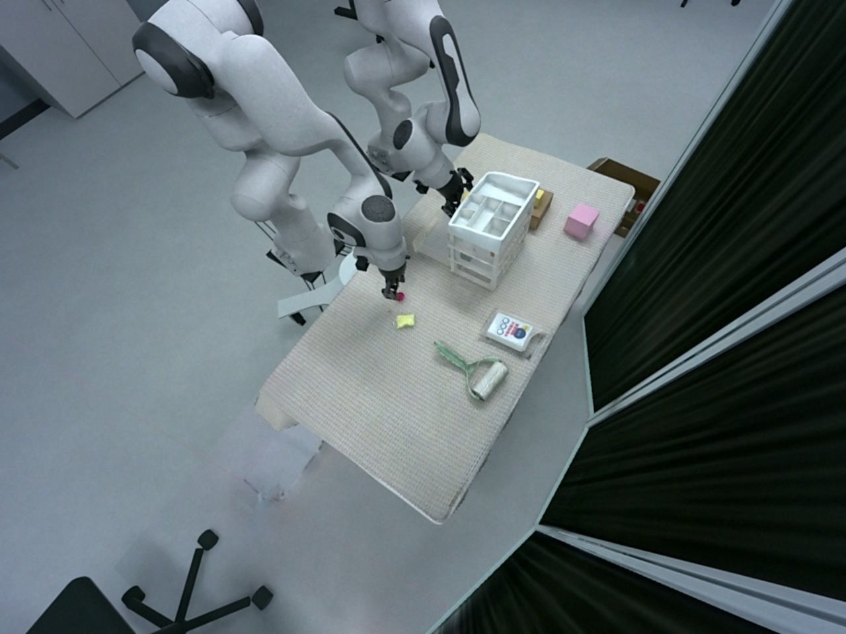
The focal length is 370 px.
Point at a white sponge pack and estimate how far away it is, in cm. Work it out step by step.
Location: (509, 329)
Endpoints: (487, 320), (530, 338)
Apparent size = √((530 - 487)² + (338 - 320)²) = 47 px
Actual size ≈ 12.7 cm
Depth = focal length × actual size / apparent size = 370 × 12.7 / 47 = 100.0 cm
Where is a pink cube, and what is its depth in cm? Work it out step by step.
Location: (582, 213)
Endpoints: (573, 235), (588, 206)
Apparent size = √((588 - 573)² + (235 - 206)²) = 33 px
Actual size ≈ 9.5 cm
Depth = focal length × actual size / apparent size = 370 × 9.5 / 33 = 106.5 cm
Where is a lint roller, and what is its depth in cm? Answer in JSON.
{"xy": [480, 392], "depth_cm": 92.6}
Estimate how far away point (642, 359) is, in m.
1.160
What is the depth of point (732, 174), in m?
0.804
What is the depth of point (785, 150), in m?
0.666
